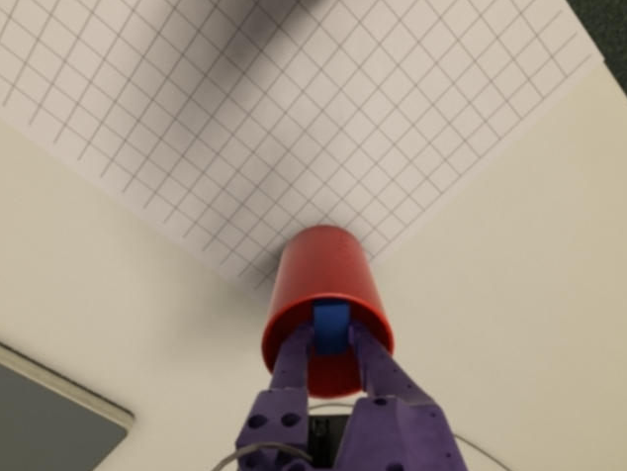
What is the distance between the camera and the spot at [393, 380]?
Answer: 122 millimeters.
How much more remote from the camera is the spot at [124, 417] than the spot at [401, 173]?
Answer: 81 millimeters.
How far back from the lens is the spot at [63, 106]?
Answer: 203 millimeters.
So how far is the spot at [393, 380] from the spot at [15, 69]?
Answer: 281 millimeters.
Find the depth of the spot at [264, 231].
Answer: 234 millimeters.
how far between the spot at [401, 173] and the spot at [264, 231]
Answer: 109 millimeters.
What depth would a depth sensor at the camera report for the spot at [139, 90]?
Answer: 198 millimeters.
